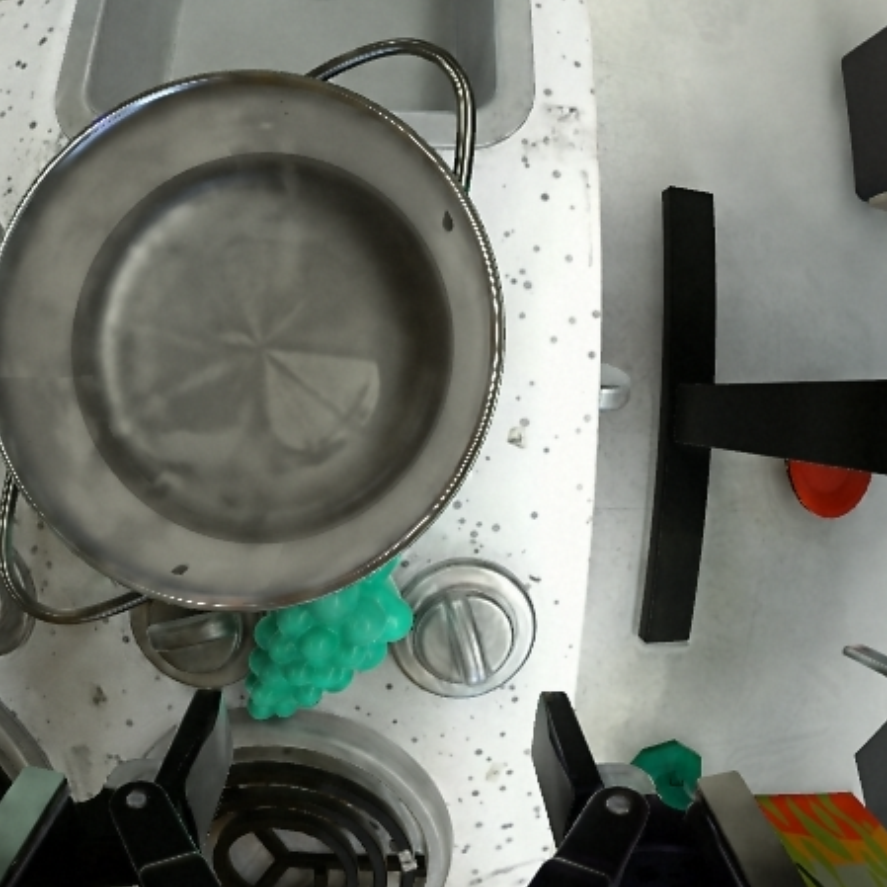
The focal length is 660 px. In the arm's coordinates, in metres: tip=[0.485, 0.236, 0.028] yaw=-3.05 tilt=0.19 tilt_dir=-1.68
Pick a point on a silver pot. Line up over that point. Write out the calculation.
Silver pot: at (157, 330)
Spot straight below the gripper: (380, 638)
Error right in the image ≈ -0.071 m
Error up in the image ≈ 0.099 m
Image right, in the arm's axes = (cos(yaw), sin(yaw)) = (cos(-3.05), sin(-3.05)) = (-0.996, -0.091)
Image up, in the arm's axes = (-sin(yaw), cos(yaw)) = (0.091, -0.996)
Move = error right · image right + error up · image up = -0.071 · (-0.996, -0.091) + 0.099 · (0.091, -0.996) = (0.080, -0.092) m
Target = tip + move = (0.485, 0.236) + (0.080, -0.092) = (0.565, 0.144) m
Distance to move = √(0.080² + (-0.092)²) = 0.122 m
Lined up before moving (within 0.02 m)? 0.122 ≥ 0.02, so no
